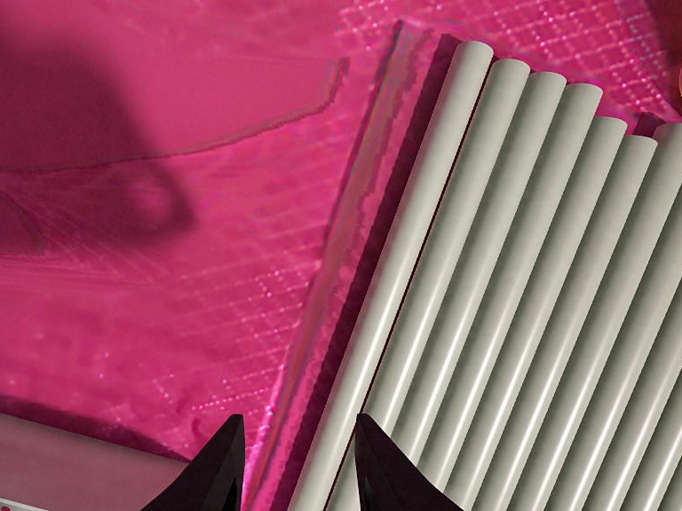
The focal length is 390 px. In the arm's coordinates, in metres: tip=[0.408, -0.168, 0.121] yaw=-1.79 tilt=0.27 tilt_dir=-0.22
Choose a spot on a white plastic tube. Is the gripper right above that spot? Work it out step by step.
White plastic tube: pixel (443, 129)
Where the gripper would land: (298, 327)
Error right in the picture ~ 0.070 m
Error up in the picture ~ 0.101 m
Picture right, in the arm's axes = (cos(yaw), sin(yaw)) = (cos(-1.79), sin(-1.79)) = (-0.217, -0.976)
Picture up, in the arm's axes = (-sin(yaw), cos(yaw)) = (0.976, -0.217)
Move = error right * picture right + error up * picture up = 0.070 * (-0.217, -0.976) + 0.101 * (0.976, -0.217) = (0.083, -0.090) m
Target = tip + move = (0.408, -0.168) + (0.083, -0.090) = (0.491, -0.258) m
Length of the move = sqrt(0.083**2 + (-0.090)**2) = 0.122 m
Lined up (within 0.02 m)? 0.122 >= 0.02, so no
